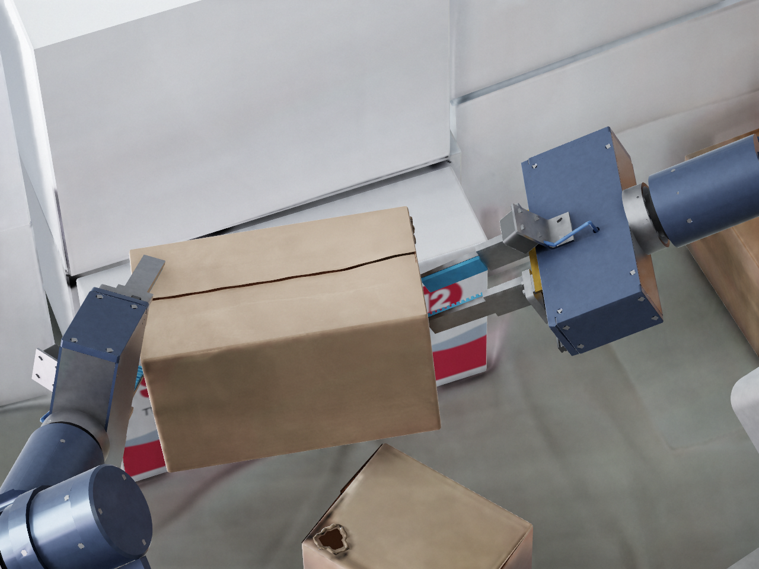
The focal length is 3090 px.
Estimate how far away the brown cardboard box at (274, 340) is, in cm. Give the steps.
True size ≈ 21.2 cm
Edges: (140, 362), (428, 317)
Size in the image = sqrt((428 - 140)^2 + (362 - 317)^2) = 291 px
Depth = focal length * true size / size in the image = 3090 * 21.2 / 291 = 225.1 cm
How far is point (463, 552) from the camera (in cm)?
233.4
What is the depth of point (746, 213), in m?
2.221
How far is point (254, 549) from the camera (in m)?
2.585
